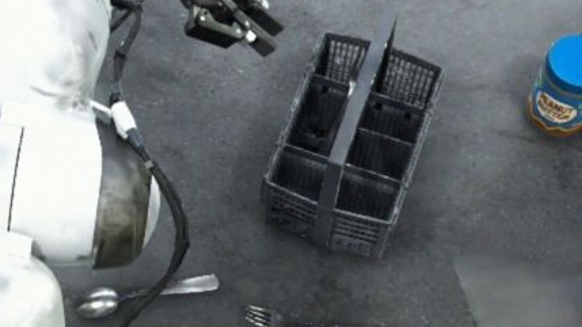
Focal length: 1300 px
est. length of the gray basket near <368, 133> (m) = 0.3
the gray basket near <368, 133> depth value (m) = 1.5
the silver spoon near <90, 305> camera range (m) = 1.5
